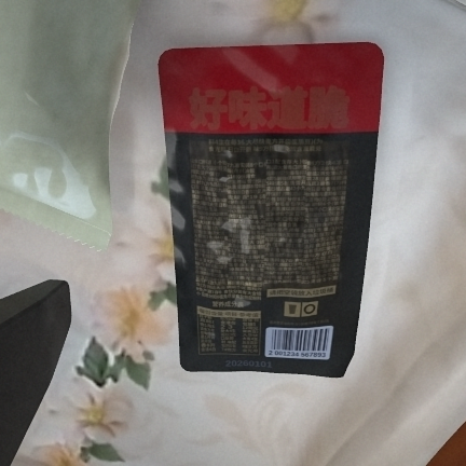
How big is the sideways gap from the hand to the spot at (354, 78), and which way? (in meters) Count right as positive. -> 0.032
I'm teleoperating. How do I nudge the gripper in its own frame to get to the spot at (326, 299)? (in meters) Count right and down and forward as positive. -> (0.031, 0.045, 0.092)
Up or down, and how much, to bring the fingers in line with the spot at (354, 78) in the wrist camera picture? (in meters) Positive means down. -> -0.042
